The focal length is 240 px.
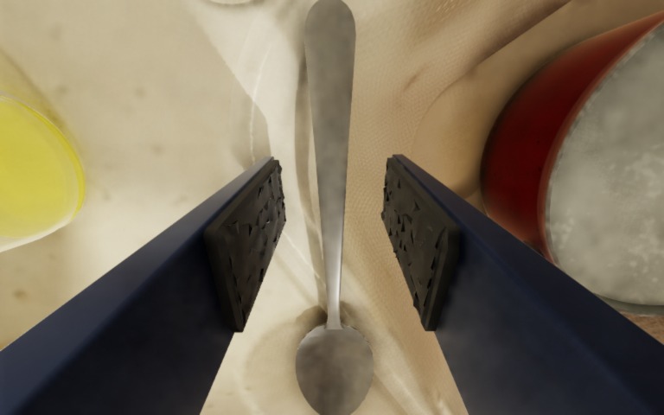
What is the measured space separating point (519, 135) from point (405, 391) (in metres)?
0.17

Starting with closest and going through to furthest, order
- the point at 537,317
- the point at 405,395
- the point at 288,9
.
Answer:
the point at 537,317 < the point at 288,9 < the point at 405,395

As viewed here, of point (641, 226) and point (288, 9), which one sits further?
point (641, 226)

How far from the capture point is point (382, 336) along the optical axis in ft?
0.42

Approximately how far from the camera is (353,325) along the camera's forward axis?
0.13 m

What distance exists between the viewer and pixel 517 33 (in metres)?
0.16

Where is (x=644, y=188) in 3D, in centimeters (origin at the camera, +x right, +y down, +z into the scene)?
(19.4, -1.2, 14.6)

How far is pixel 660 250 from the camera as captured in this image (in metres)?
0.15

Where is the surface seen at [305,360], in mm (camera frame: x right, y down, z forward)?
(-14, 80, 123)

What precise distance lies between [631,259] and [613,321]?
216 mm

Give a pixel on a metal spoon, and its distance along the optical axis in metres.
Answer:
(326,359), 0.128 metres

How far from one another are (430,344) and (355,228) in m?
0.10

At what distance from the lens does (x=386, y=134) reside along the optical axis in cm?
17.3

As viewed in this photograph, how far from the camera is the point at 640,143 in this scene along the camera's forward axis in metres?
0.14

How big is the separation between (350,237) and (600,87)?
0.14 metres

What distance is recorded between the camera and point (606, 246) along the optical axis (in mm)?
154

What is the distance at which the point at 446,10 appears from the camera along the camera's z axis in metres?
0.11

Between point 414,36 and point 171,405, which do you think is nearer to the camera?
point 171,405
